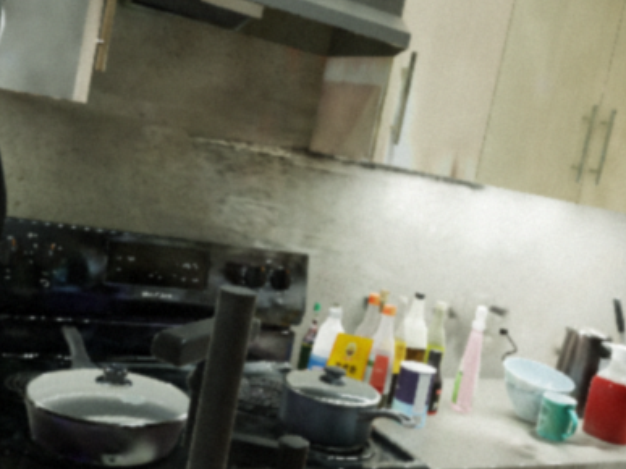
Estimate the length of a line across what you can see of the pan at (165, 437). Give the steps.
True size ≈ 21.7 cm
Edges: (30, 428), (174, 446)
Apparent size = √((174 − 30)² + (446 − 428)²) = 145 px
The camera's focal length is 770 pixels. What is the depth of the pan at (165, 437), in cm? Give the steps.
Depth = focal length × true size ÷ apparent size = 770 × 21.7 ÷ 145 = 115.2 cm
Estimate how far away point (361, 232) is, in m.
2.089
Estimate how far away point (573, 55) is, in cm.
194.8
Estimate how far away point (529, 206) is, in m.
2.381
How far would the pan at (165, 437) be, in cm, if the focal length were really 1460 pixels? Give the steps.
Depth = focal length × true size ÷ apparent size = 1460 × 21.7 ÷ 145 = 218.5 cm
